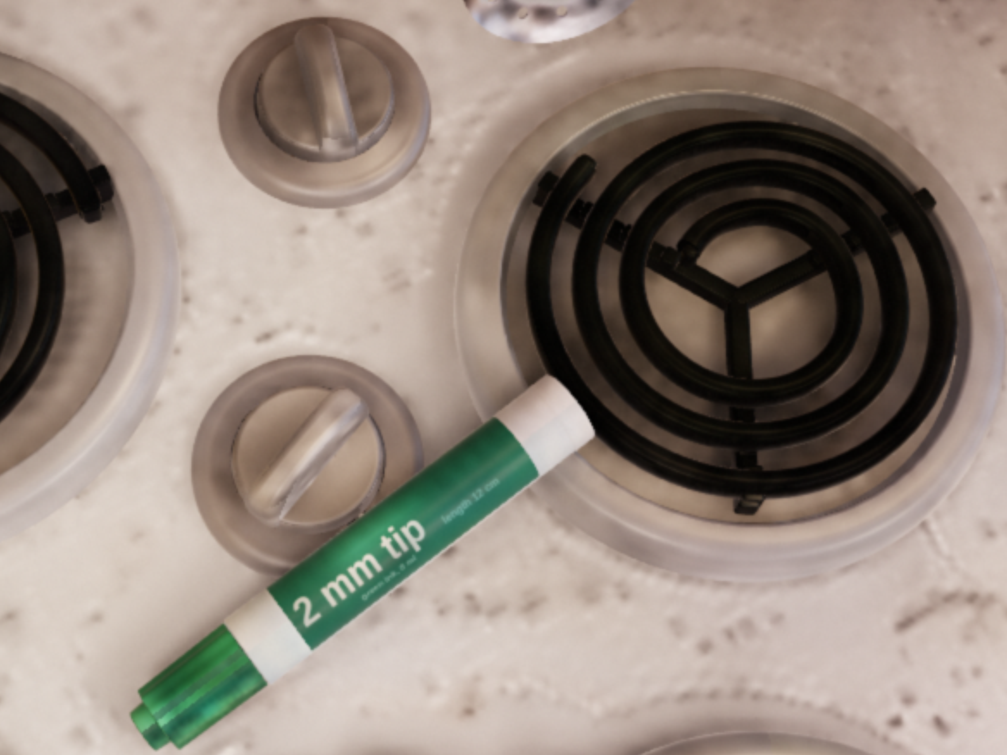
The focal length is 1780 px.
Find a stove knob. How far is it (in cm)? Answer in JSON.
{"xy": [293, 473], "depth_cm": 39.6}
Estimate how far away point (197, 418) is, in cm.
42.1
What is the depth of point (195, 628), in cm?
39.9
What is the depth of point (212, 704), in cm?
37.7
